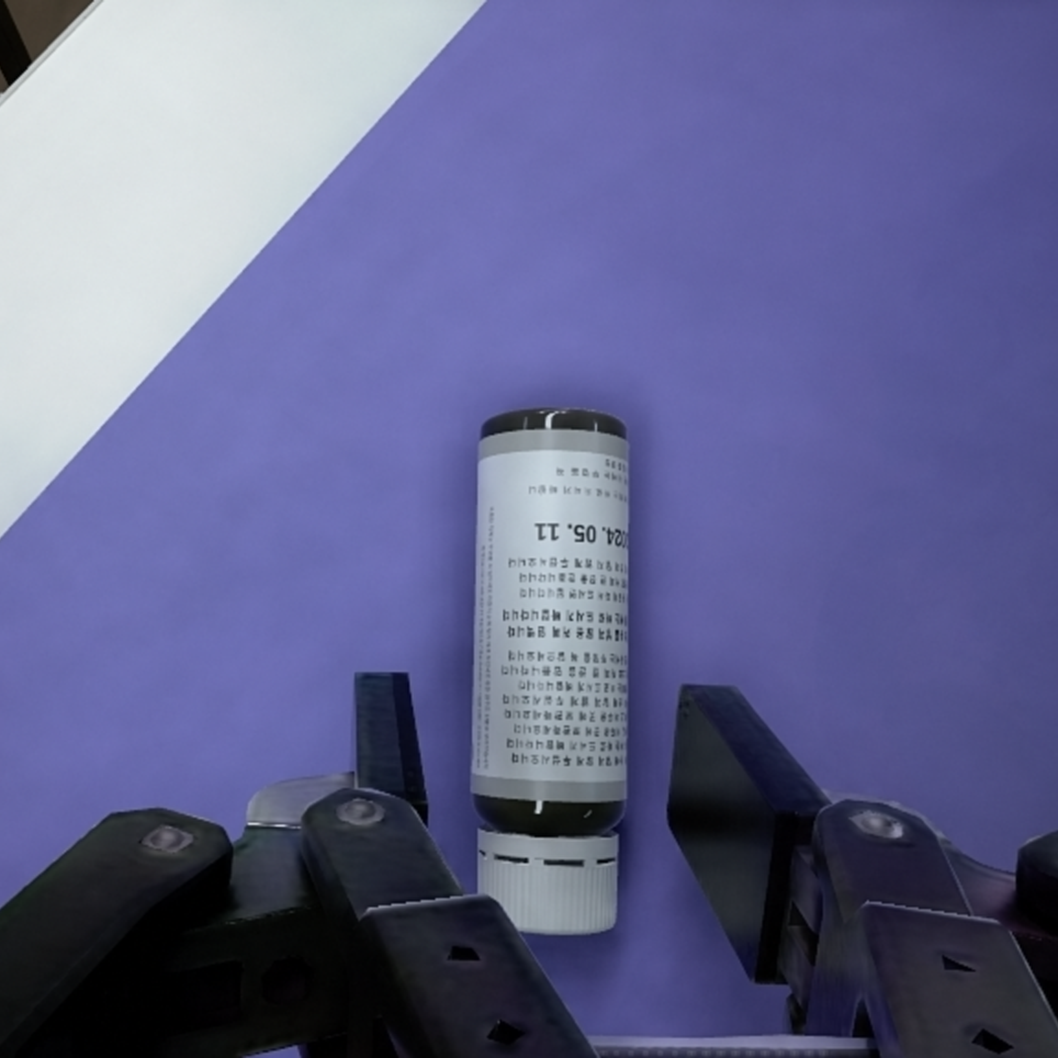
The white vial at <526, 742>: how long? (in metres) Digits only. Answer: 0.08
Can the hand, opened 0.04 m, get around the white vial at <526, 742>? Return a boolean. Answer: true
